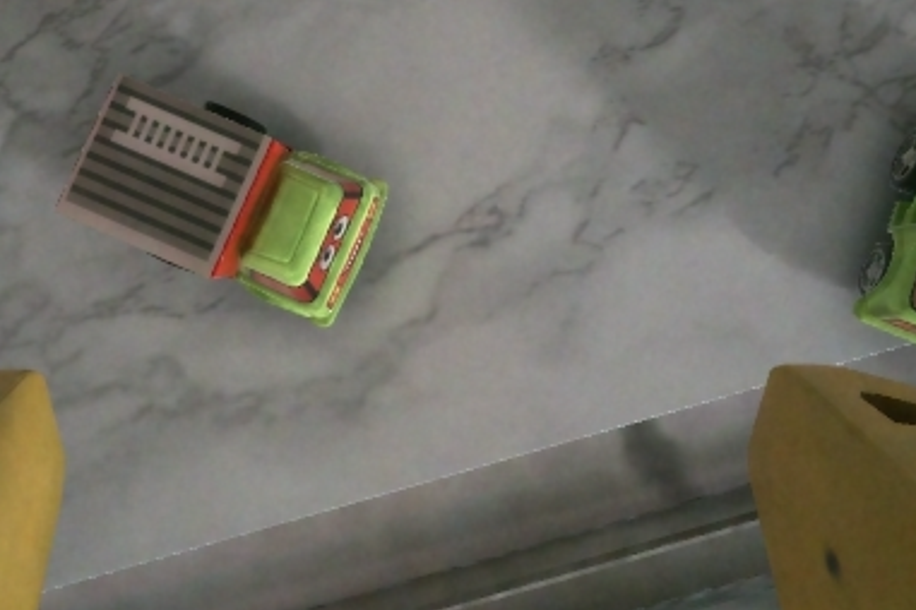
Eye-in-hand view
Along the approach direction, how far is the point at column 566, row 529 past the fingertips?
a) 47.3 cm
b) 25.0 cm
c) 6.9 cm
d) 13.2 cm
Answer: c
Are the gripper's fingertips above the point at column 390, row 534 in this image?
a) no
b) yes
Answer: b
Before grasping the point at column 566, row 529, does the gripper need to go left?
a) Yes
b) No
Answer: b
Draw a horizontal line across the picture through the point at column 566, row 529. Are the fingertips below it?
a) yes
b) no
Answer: b
